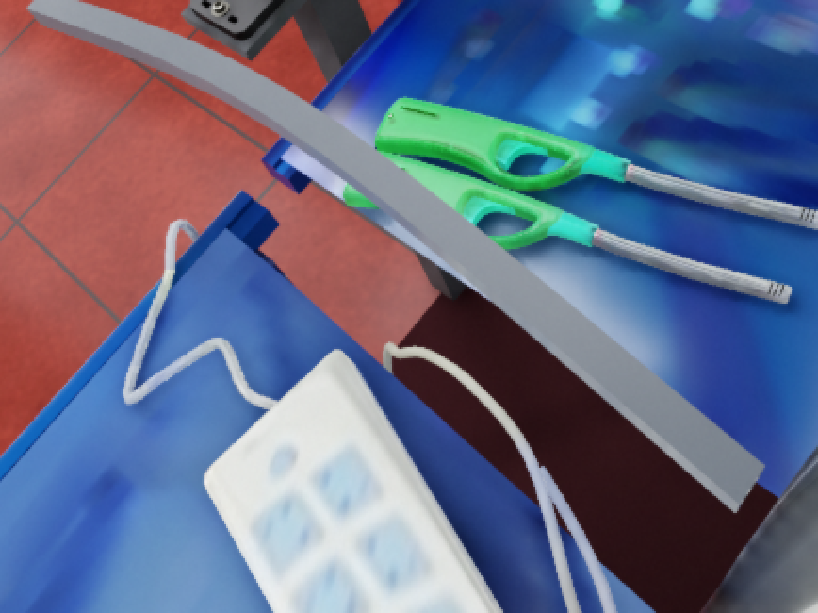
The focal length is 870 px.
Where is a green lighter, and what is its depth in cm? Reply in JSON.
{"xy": [475, 198], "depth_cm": 54.8}
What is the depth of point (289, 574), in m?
0.464
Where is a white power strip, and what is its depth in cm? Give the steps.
Location: (334, 538)
Endpoints: (254, 578), (423, 478)
Size in pixels = √((423 − 254)² + (578 − 478)²) = 196 px
Real size ≈ 10.6 cm
Depth = focal length × real size ÷ size in pixels = 870 × 10.6 ÷ 196 = 47.1 cm
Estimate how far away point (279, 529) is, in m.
0.476
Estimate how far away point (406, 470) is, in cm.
47.1
